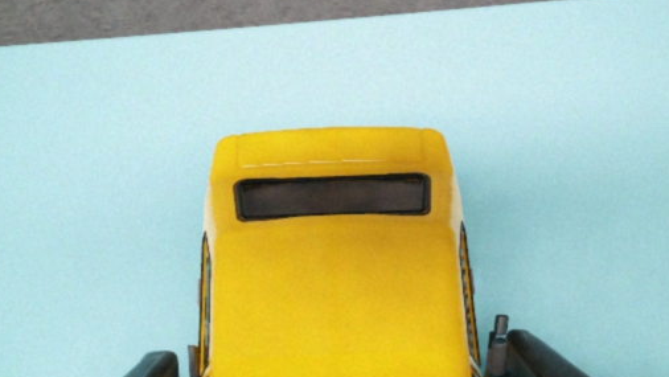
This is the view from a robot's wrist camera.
what depth is the spot at pixel (554, 323) at
Measure in inches. No need to be exact.

7 inches

Distance, the spot at pixel (181, 160) to the spot at pixel (451, 180)? Measure in inches. No need to be exact.

3 inches

So how far away from us is the spot at pixel (390, 356) in this picture? Measure in inches. No need to be exact.

4 inches

how far away is the spot at pixel (427, 266) from the camera in this shot
Measure in inches. No need to be exact.

5 inches

How far away does the spot at pixel (181, 160) sit from the point where this was shot? Measure in inches. No need to be exact.

8 inches

